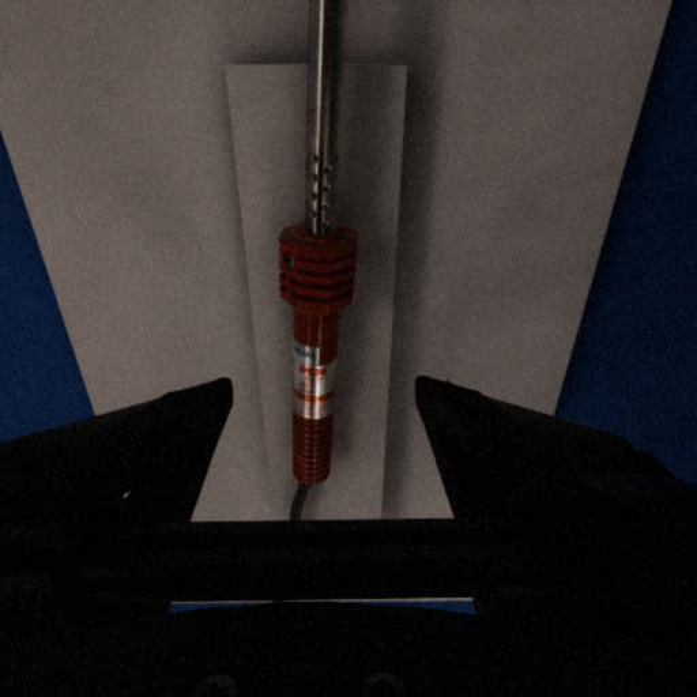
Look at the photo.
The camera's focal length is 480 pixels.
Operator: Find the distance between the red soldering iron seen at x=311, y=292 and the camera.
Robot: 15.3 centimetres
Operator: Is point x=512, y=305 nearer the camera than point x=573, y=102 is? (Y/N)
Robot: N
Operator: Estimate depth: point x=82, y=366.
Robot: 21.5 centimetres
Operator: What is the Euclidean distance between the red soldering iron seen at x=311, y=292 and point x=573, y=102?
Robot: 11.1 centimetres
Operator: What is the depth value of point x=635, y=210?
Robot: 20.1 centimetres
Operator: So is point x=257, y=272 further from the camera than 10 centimetres, would you say? (Y/N)
Robot: Y
Operator: farther from camera: point x=260, y=165 than point x=249, y=561? (Y/N)
Robot: Y
